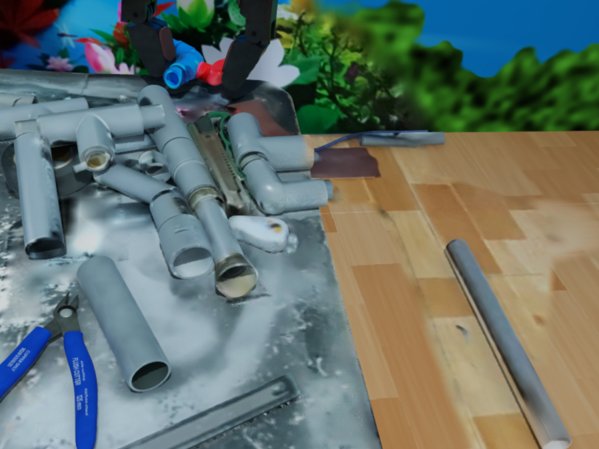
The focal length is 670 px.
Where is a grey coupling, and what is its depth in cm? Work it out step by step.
Position in the image: (185, 231)
Edge pixels: (160, 242), (202, 226)
Size in the image = sqrt((202 - 160)^2 + (242 - 226)^2) = 45 px
True size ≈ 3.2 cm
Depth = focal length * true size / size in the image = 670 * 3.2 / 45 = 47.6 cm
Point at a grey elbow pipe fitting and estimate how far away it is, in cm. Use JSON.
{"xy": [304, 193], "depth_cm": 52.8}
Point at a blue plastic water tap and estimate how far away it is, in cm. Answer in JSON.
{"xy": [209, 74], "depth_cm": 65.6}
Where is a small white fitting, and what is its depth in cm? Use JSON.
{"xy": [266, 231], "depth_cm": 49.3}
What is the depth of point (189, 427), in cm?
36.9
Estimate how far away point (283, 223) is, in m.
0.504
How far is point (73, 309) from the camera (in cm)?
42.4
